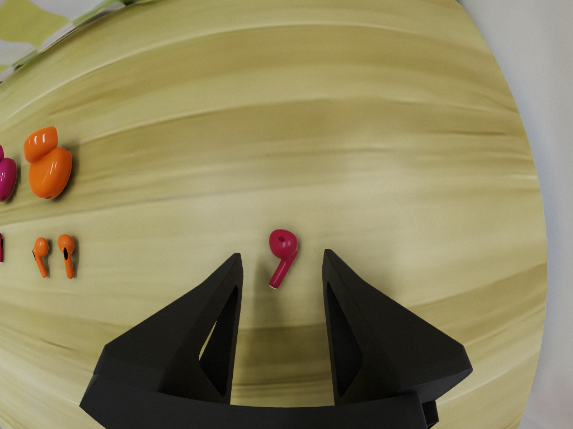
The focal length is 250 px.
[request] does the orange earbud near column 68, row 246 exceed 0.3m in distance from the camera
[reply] No
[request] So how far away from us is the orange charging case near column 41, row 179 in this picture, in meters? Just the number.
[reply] 0.125
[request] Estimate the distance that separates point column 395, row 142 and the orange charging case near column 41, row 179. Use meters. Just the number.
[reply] 0.261
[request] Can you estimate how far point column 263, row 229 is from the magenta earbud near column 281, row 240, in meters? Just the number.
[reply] 0.017
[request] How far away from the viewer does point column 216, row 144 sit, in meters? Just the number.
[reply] 0.152
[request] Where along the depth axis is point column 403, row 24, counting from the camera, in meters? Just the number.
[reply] 0.168
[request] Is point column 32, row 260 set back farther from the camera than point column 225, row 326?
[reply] Yes
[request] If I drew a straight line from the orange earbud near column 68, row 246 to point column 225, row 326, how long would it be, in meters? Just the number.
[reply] 0.140
